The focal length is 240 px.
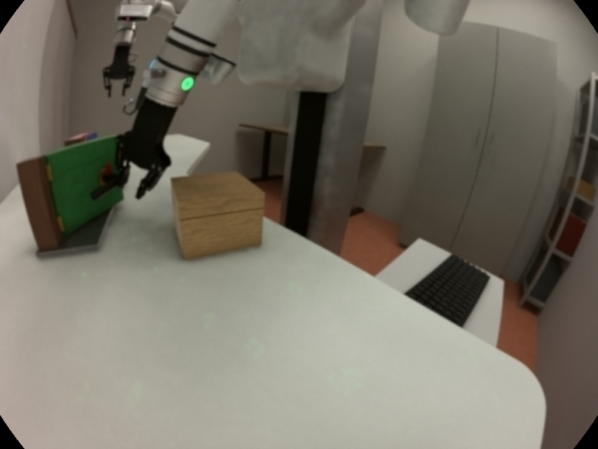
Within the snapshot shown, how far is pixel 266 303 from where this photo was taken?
0.729ft

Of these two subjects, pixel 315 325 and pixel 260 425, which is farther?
pixel 315 325

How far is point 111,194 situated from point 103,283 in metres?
0.196

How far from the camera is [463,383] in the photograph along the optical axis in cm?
14.4

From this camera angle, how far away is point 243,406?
128 mm

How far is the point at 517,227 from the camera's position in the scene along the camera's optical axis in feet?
3.884

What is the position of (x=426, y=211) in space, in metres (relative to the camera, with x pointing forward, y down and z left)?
(1.684, -0.095, -0.970)

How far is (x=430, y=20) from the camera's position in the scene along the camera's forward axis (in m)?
0.169

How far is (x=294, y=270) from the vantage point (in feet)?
0.901

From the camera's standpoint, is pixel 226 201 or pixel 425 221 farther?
pixel 425 221

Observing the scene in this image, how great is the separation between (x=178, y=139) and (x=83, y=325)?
1195 millimetres

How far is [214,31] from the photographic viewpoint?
0.184m

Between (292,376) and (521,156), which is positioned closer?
(292,376)

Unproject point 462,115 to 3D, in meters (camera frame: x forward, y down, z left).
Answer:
(1.298, -0.746, -1.119)

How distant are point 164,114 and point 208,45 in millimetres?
94

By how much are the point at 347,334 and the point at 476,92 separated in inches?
70.85

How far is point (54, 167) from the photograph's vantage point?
19.5cm

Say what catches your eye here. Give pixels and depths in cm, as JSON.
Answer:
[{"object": "lever", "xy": [108, 186], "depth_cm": 27.0}, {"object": "box", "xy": [225, 216], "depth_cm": 26.5}]
